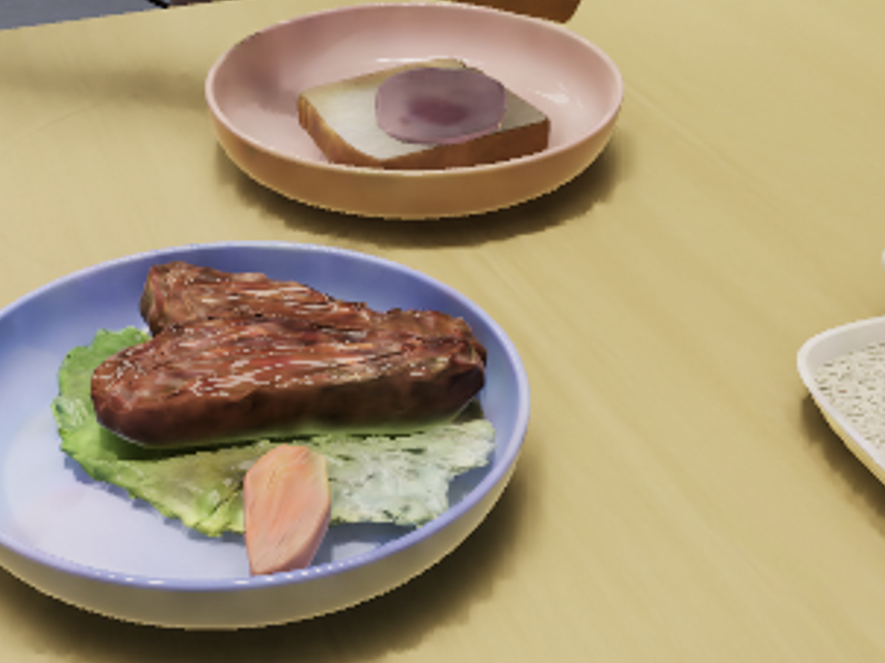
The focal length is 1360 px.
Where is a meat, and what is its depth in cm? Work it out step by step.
Pixel: (273, 379)
Edge pixels: (90, 389), (482, 365)
Span in the image = sqrt((482 - 90)^2 + (389 - 365)^2) = 393 px
Real span: about 13.9 cm
Depth = focal length * real span / span in the image = 1360 * 13.9 / 393 = 48.1 cm
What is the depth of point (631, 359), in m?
0.55
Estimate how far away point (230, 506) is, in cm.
46.0
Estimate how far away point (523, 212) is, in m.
0.64
